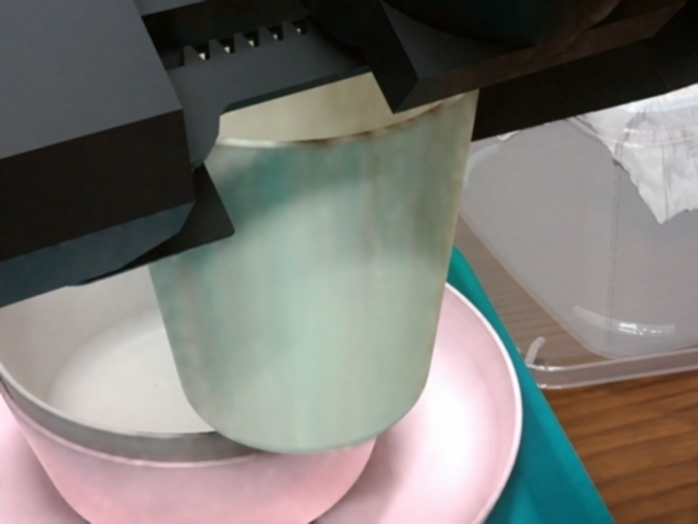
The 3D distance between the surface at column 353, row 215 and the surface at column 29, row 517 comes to 186 mm.
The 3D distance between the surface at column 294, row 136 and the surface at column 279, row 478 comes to 92 mm.
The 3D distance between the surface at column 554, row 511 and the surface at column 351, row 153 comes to 180 mm.
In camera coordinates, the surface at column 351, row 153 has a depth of 231 mm.
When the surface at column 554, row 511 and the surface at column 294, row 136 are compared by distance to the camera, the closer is the surface at column 294, row 136.
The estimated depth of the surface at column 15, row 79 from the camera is 158 mm.
